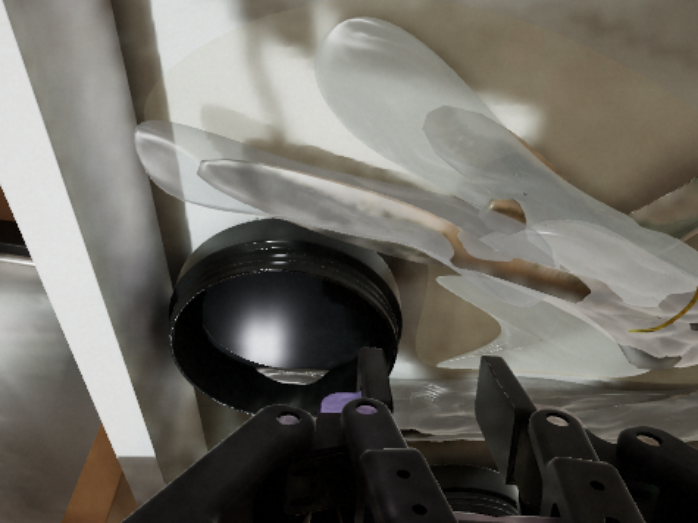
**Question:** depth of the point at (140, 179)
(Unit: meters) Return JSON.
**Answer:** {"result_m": 0.176}

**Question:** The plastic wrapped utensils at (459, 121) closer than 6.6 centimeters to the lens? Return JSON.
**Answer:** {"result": false}

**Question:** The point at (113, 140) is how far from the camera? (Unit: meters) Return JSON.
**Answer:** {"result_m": 0.153}

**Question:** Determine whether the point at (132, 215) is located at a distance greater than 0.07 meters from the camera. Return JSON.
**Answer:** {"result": true}

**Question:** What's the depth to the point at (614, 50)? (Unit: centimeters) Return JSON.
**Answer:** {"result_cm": 15.8}

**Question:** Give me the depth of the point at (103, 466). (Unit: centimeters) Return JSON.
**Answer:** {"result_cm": 23.6}

